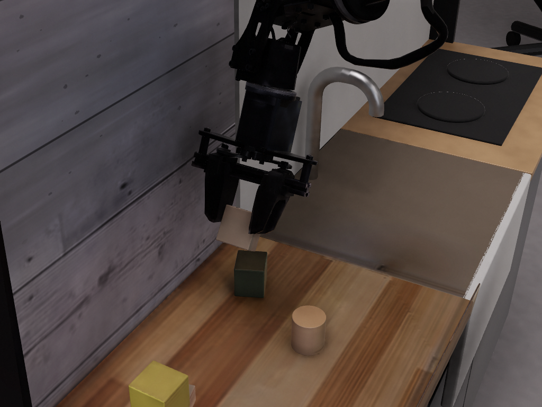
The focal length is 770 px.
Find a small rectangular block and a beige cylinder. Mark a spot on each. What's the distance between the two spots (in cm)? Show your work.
Small rectangular block: at (234, 217), depth ~ 59.6 cm
Beige cylinder: at (305, 339), depth ~ 62.0 cm
Difference in the image plane ~ 11.4 cm
Depth difference = 62.0 - 59.6 = 2.4 cm
Total distance = sqrt(difference in the image plane**2 + depth difference**2) = sqrt(11.4**2 + 2.4**2) = 11.6 cm
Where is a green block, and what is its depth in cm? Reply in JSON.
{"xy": [248, 266], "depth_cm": 67.9}
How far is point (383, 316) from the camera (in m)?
0.672
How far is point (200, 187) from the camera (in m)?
0.691
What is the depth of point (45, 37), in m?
0.466
